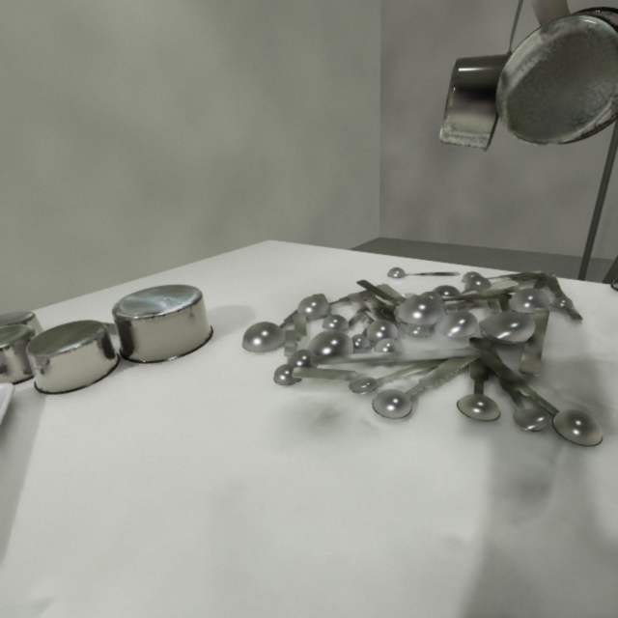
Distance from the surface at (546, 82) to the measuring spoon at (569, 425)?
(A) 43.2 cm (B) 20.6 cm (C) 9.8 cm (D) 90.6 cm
B
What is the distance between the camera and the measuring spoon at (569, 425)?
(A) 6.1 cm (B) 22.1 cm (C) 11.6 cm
B
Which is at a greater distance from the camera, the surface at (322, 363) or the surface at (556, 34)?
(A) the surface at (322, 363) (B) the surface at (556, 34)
A
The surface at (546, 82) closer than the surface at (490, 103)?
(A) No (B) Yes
B
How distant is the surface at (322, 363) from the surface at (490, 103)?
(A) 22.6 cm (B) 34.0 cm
A
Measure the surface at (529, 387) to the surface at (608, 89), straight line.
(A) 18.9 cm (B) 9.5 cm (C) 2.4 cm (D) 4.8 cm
A
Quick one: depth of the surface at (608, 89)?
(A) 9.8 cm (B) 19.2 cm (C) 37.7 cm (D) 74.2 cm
B
